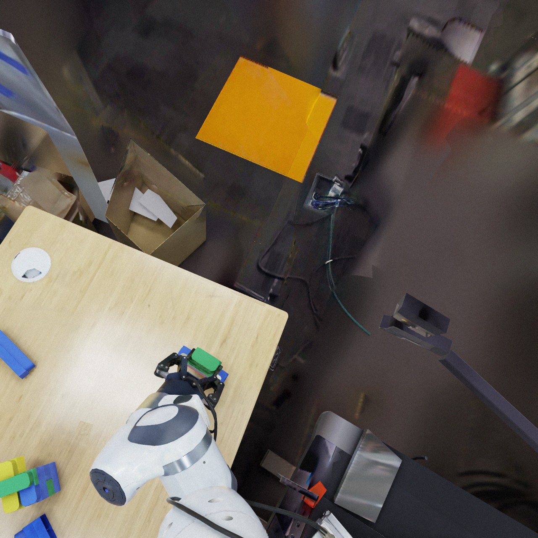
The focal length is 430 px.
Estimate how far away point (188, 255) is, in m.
1.968
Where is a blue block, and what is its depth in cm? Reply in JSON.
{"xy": [21, 362], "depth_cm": 99.1}
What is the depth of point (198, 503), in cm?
42.0
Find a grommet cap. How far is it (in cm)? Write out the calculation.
Pixel: (28, 261)
Edges: (12, 264), (49, 264)
Size in pixels = 49 - 12 = 37 px
True size ≈ 8.9 cm
Distance from the camera = focal length · true size / size in pixels = 430 · 8.9 / 37 = 103.4 cm
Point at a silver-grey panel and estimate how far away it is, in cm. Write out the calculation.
Pixel: (370, 462)
Edges: (353, 512), (384, 443)
Size in pixels = √((384 - 353)² + (512 - 443)²) = 76 px
True size ≈ 16.3 cm
Distance from the camera = focal length · true size / size in pixels = 430 · 16.3 / 76 = 92.2 cm
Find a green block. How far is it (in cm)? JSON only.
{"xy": [201, 357], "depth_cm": 90.6}
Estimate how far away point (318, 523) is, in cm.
91.8
